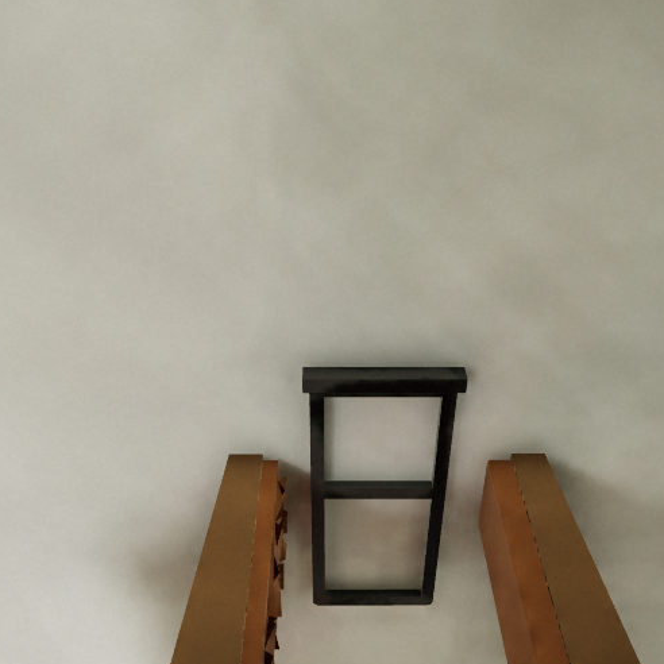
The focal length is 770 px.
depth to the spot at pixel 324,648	12.2 centimetres
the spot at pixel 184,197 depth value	7.9 centimetres
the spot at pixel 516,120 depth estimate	7.4 centimetres
